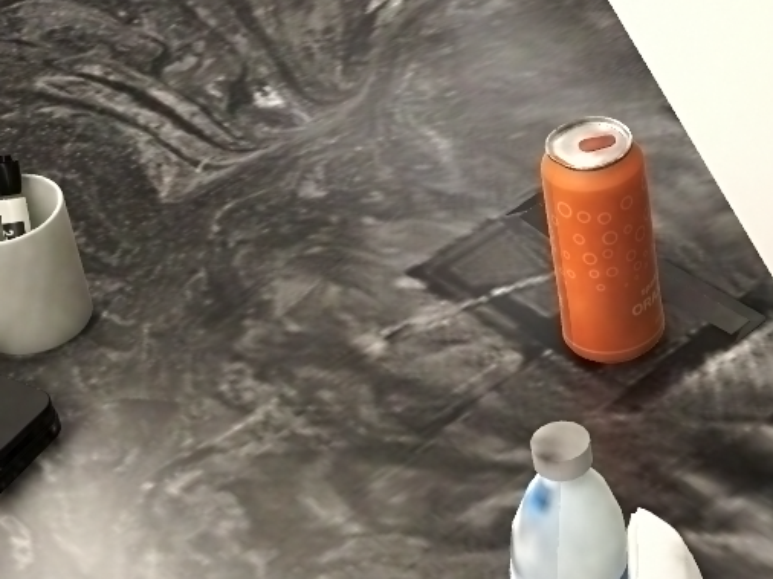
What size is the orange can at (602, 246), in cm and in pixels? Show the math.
Actual span ≈ 16.1 cm
Endpoints: (586, 116), (617, 361)
Apparent span = √((617 − 586)² + (361 − 116)²) = 247 px
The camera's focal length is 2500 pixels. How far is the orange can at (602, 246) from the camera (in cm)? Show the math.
Distance = focal length × actual span / apparent span = 2500 × 16.1 / 247 = 163.0 cm
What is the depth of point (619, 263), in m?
1.559
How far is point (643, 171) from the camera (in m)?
1.545
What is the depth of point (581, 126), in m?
1.561
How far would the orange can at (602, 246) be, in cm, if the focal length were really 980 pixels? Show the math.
Distance = focal length × actual span / apparent span = 980 × 16.1 / 247 = 63.9 cm
